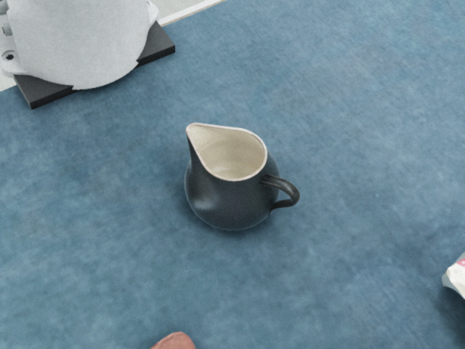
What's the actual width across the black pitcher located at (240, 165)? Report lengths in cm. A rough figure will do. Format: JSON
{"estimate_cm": 9}

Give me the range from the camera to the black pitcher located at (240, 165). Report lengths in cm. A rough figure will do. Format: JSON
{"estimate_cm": 80}

